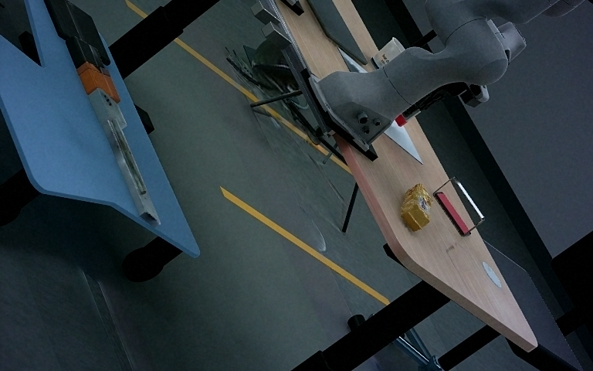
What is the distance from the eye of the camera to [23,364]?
157.13 inches

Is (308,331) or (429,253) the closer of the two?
(429,253)

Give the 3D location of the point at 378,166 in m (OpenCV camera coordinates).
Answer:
(0.189, -0.044, 4.465)

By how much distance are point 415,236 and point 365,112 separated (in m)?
0.30

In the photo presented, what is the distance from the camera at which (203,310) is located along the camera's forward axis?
16.621 feet

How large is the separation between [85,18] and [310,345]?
3.970 ft

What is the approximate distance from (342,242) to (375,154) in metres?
2.19

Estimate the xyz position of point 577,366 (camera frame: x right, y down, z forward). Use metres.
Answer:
(0.868, 0.560, 6.004)

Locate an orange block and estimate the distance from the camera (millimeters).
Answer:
[91, 81], 4767 millimeters

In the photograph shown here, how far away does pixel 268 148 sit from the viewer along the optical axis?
6554 mm

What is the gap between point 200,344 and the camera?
4896mm

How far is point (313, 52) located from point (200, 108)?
1.58 meters

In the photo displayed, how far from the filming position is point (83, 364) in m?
4.23

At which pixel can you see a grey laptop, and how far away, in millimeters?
(326, 12), 4982 millimeters

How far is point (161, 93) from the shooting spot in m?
5.93

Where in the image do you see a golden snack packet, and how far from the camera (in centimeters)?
(409, 214), 431.7 centimeters

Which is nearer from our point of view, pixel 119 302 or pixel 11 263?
pixel 11 263

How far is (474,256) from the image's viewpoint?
471.7 centimetres

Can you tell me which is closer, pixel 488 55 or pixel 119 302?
pixel 488 55

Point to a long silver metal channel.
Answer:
(137,198)

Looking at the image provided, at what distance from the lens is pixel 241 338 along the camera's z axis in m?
5.17
